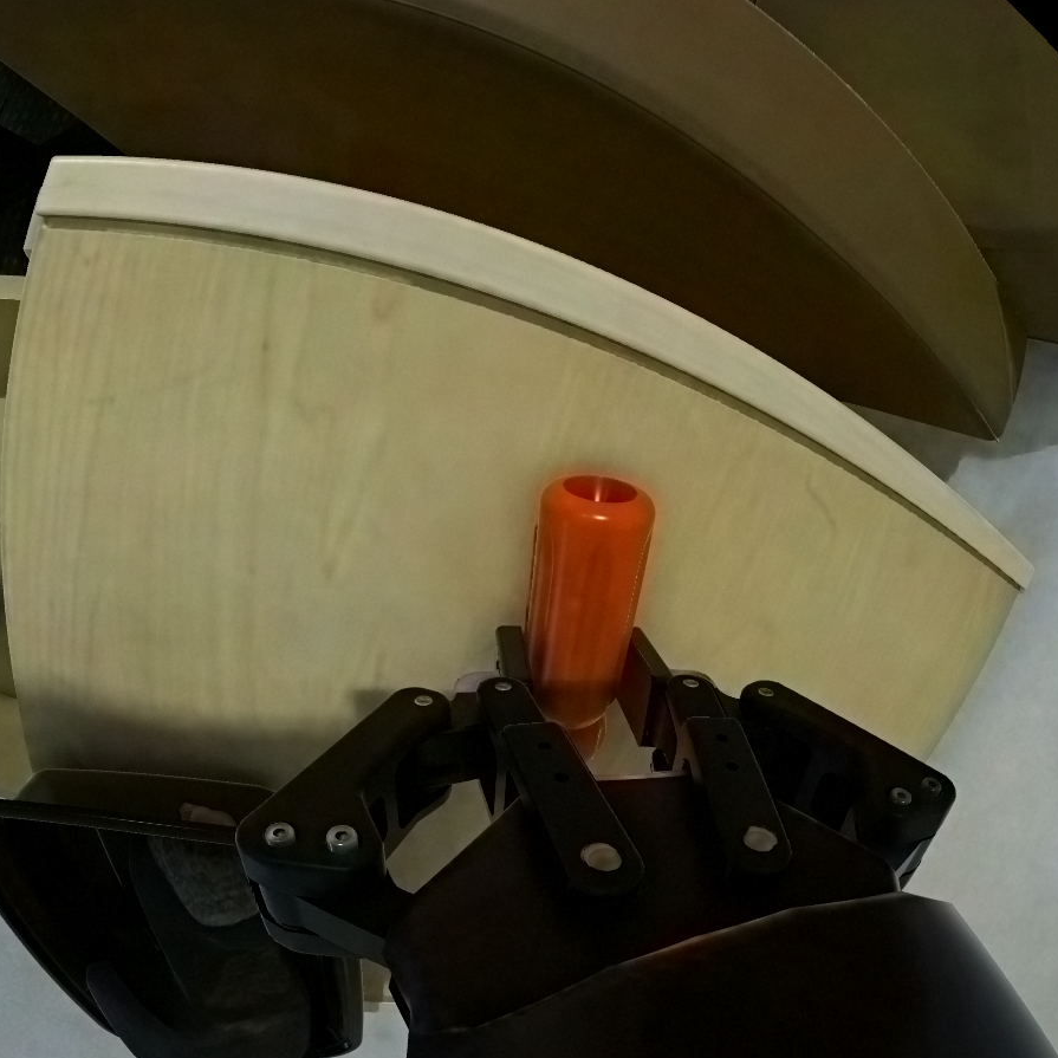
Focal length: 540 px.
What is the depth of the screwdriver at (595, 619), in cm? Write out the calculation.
Actual size: about 2.9 cm
Edges: (529, 606), (633, 627)
Size in pixels = sqrt((633 - 529)^2 + (627 - 606)^2) = 106 px
Depth = focal length * actual size / size in pixels = 540 * 2.9 / 106 = 14.8 cm
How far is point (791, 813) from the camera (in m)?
0.078
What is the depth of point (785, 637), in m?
0.199
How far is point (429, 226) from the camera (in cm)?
11.6
